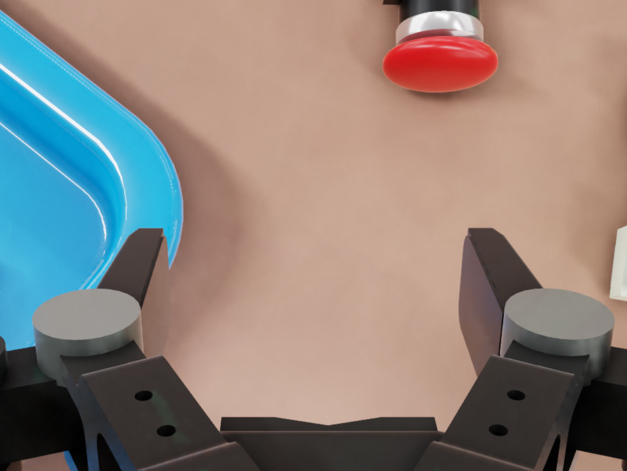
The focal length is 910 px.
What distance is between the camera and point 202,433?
0.118 metres

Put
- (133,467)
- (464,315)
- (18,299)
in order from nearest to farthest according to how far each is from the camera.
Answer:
(133,467) → (464,315) → (18,299)

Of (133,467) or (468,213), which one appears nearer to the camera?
(133,467)

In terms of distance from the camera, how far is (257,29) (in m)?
0.335

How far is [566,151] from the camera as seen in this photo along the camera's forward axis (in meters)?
0.330

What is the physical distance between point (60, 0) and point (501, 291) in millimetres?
232

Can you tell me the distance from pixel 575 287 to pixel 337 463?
0.723 ft

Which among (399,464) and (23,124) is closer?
(399,464)

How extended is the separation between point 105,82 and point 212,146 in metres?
0.046

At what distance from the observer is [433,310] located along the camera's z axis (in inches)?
12.66

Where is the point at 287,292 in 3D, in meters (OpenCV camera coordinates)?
(-0.009, 0.020, 0.322)

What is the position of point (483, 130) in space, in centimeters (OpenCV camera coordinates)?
(6.1, -3.8, 33.1)

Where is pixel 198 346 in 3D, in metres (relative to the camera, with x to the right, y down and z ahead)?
(-0.040, 0.039, 0.318)

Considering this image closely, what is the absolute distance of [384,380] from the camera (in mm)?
318

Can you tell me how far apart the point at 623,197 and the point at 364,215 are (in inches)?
3.64

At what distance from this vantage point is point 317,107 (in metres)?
0.331

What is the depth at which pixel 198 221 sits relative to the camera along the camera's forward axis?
12.77 inches

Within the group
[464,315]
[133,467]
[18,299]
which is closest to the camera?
[133,467]

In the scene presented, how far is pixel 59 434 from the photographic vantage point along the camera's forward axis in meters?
0.151

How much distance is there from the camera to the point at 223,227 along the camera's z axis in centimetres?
32.4

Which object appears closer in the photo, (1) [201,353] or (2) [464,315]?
(2) [464,315]

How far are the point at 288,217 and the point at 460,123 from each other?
0.071 m

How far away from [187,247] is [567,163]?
0.457 ft
